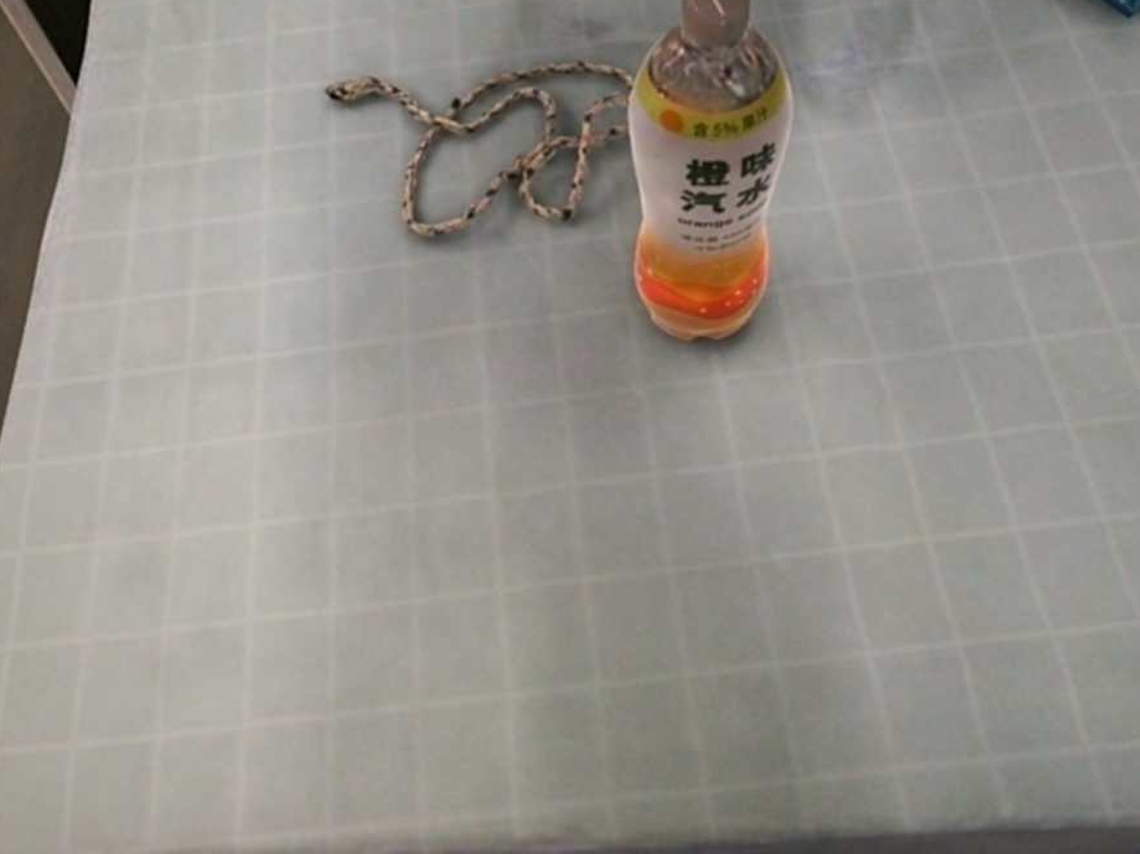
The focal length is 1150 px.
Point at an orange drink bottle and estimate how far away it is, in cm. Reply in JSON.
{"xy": [692, 151], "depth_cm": 45.7}
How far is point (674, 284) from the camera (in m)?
0.55
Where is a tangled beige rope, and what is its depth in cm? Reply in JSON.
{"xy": [446, 122], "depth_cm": 66.6}
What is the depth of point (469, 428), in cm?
57.8
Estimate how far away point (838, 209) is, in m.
0.62
